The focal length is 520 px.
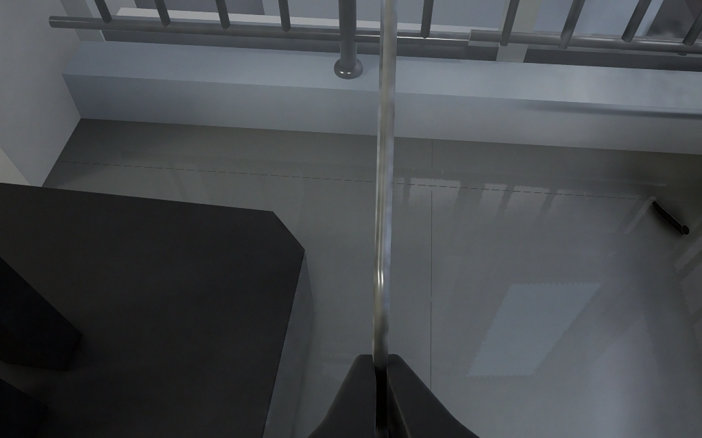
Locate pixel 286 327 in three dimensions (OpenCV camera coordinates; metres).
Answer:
(-0.085, 0.143, 0.682)

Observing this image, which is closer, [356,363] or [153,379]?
[356,363]

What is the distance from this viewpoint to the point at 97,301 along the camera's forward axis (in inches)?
27.86

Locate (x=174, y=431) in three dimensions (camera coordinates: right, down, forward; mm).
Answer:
(-206, 249, 607)

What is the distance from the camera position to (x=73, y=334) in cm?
65.9

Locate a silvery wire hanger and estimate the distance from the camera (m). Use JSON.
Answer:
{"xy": [386, 103], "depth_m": 0.101}

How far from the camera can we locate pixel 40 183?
1137mm

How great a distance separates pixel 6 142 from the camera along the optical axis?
1027 millimetres

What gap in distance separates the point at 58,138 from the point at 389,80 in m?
1.29

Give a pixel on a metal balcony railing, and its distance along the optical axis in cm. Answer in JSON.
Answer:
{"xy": [628, 44], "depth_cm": 104.0}

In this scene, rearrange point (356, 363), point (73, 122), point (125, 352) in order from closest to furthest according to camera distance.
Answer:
point (356, 363), point (125, 352), point (73, 122)

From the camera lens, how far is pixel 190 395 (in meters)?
0.63

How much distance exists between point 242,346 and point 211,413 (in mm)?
88

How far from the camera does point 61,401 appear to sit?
629mm

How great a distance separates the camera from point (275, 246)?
75.6cm

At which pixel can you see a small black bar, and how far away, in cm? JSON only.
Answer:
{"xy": [665, 213], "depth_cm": 105.8}

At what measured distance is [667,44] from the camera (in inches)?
40.73

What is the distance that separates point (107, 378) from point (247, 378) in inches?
6.85

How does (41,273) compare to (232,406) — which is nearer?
(232,406)

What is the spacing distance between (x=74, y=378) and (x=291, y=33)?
77.0 centimetres
